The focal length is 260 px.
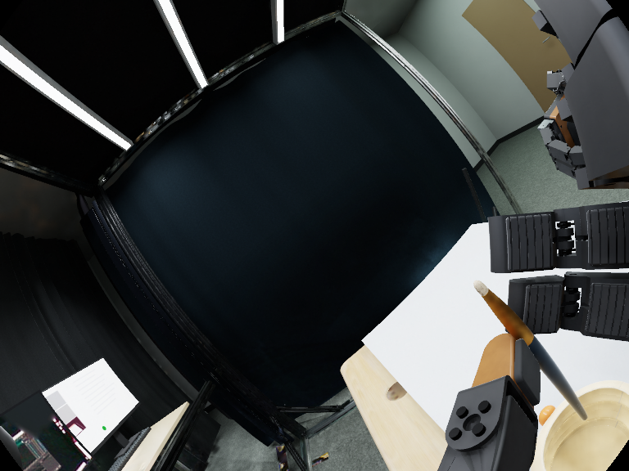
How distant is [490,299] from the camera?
75mm

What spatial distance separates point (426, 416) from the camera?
31.2cm

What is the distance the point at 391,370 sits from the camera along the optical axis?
458 millimetres

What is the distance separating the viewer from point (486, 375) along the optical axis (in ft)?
0.231

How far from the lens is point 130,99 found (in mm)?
978

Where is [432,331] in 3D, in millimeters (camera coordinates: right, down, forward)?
(245, 199, 471)

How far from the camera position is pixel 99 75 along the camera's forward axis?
27.71 inches

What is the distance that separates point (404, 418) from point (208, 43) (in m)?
1.683

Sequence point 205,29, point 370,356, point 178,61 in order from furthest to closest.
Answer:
1. point 178,61
2. point 205,29
3. point 370,356

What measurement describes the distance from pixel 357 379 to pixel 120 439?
135.0cm

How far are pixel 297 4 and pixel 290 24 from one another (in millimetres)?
163

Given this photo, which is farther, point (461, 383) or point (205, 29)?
point (205, 29)

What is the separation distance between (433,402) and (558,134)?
51.3 centimetres

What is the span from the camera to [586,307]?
0.063 m

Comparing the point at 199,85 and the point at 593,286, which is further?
the point at 199,85

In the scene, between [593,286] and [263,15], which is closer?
[593,286]

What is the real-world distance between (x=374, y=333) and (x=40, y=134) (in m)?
1.567

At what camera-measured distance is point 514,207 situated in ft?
4.751

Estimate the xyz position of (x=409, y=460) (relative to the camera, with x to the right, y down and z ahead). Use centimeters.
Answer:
(13.7, 32.3, 25.2)

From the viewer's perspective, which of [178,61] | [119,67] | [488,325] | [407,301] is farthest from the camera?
[178,61]

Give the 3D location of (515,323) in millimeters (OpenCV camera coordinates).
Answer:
(75, 33, 72)

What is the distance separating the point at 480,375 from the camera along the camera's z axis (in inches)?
2.88

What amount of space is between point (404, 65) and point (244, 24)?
1.052 metres
